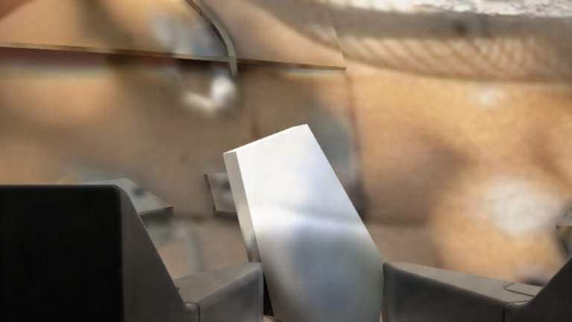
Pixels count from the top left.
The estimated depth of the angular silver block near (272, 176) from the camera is 120 millimeters.
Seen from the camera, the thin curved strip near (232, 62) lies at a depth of 290 millimeters.
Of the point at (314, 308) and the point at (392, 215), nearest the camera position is the point at (314, 308).
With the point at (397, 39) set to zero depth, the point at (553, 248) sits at -58 millimeters.
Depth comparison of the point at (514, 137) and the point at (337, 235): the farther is the point at (514, 137).
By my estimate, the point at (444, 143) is 282 millimeters from the camera.
